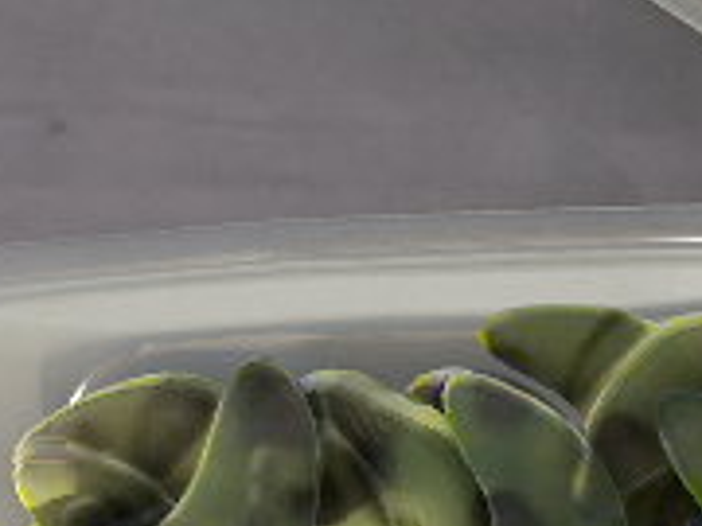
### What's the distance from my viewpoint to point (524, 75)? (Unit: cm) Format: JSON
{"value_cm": 14}

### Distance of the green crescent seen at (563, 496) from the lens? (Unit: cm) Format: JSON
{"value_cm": 11}

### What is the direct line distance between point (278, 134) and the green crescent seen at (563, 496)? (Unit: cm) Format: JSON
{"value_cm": 8}

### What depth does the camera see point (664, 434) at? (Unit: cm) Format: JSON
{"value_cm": 11}

